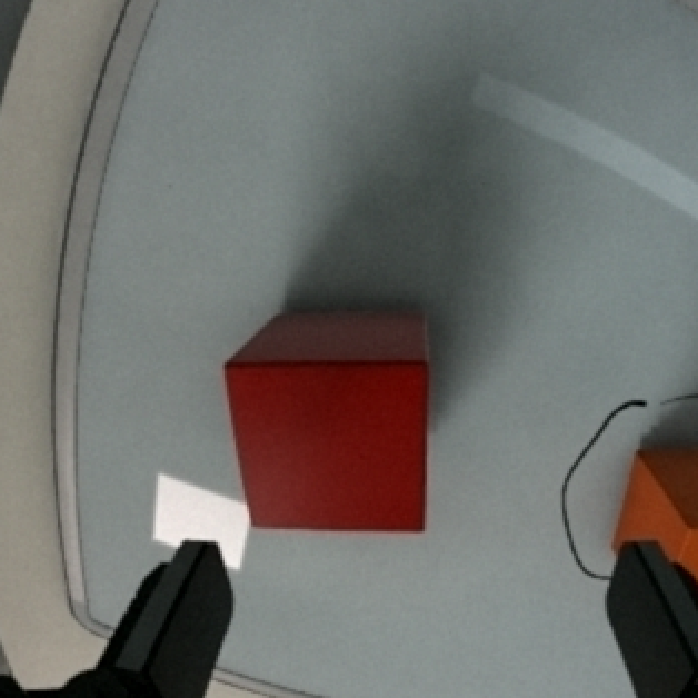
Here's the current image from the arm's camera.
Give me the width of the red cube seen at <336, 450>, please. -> That'd be about 49 millimetres.
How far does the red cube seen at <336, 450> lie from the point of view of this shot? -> 125 millimetres from the camera.
